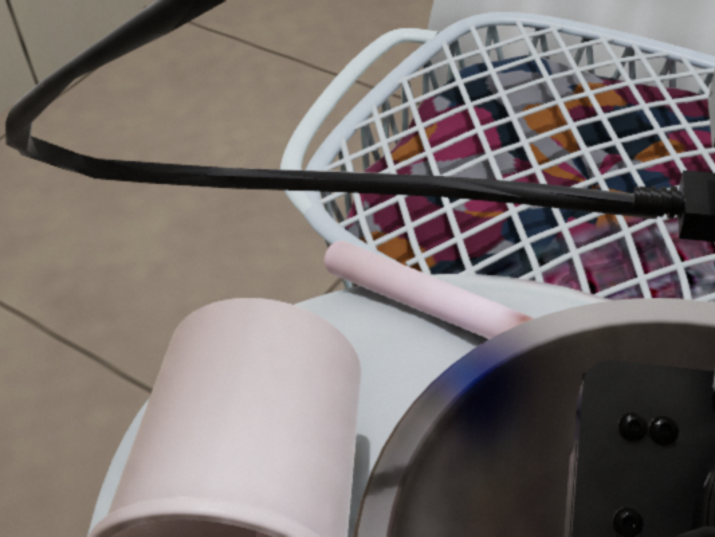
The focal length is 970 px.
Which of the white lattice near <687, 55> and the pink handled brush near <388, 281> is at the front, depth-wise? Reply in plain English.
It looks like the pink handled brush is nearer.
What's the depth of the surface at <420, 235> in this frame? Reply in plain English.
About 727 millimeters.
How far does the pink handled brush near <388, 281> sit from the white lattice near <687, 55>? Reply in plain English.
Just about 426 millimeters.
Does the surface at <338, 257> sit beyond the 300 millimeters mark from the camera? Write 1 for yes and 0 for no.
1
What's the length of the vector from the surface at <338, 257> to the surface at <649, 317>? Reply in plain English.
Close to 277 millimeters.
